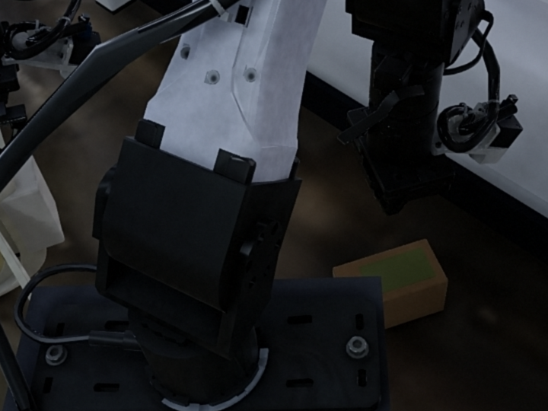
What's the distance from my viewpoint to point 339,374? 43.1 cm.
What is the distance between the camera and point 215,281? 33.7 cm.
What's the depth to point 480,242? 92.6 cm.
